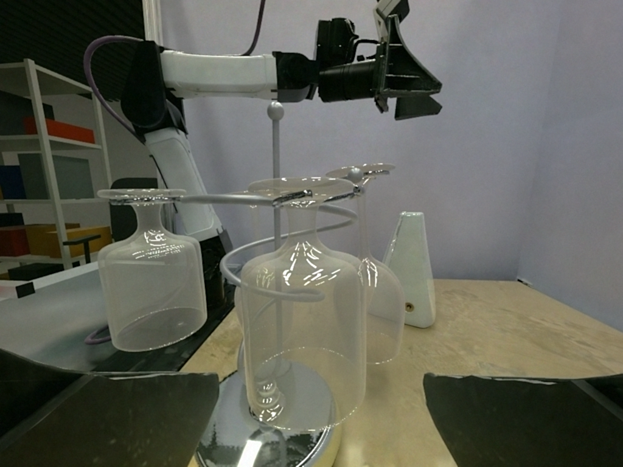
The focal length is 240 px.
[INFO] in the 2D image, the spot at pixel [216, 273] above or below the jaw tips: above
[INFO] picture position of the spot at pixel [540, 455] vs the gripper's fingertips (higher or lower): lower
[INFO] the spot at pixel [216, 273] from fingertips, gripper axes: left by 19.1 centimeters, down by 9.9 centimeters, forward by 35.9 centimeters
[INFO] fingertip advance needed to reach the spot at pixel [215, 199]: 6.2 centimeters
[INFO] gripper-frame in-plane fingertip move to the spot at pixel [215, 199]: left by 6.2 centimeters, up by 6.6 centimeters
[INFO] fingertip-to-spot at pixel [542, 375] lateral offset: right by 30.2 centimeters
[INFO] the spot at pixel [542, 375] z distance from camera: 31.3 centimeters
